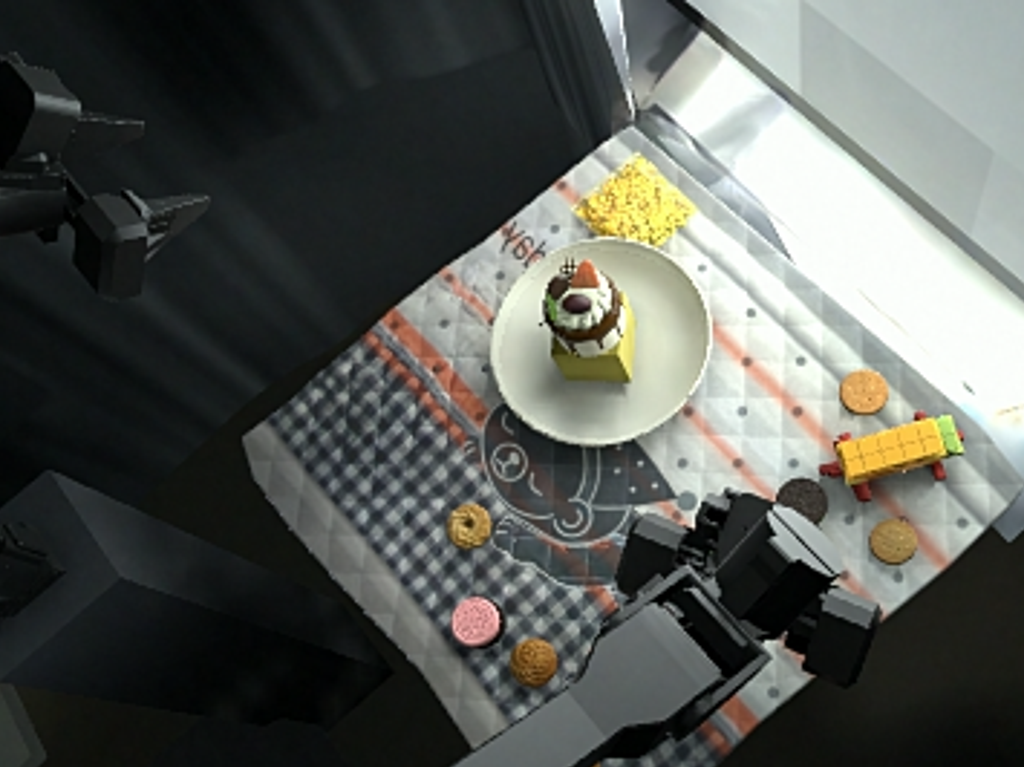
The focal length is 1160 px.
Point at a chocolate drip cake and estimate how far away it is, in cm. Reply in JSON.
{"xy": [592, 301], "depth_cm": 91.7}
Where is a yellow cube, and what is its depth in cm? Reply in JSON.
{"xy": [615, 358], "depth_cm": 96.3}
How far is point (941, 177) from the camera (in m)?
0.968
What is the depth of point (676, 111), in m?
1.130
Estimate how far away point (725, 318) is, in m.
1.020
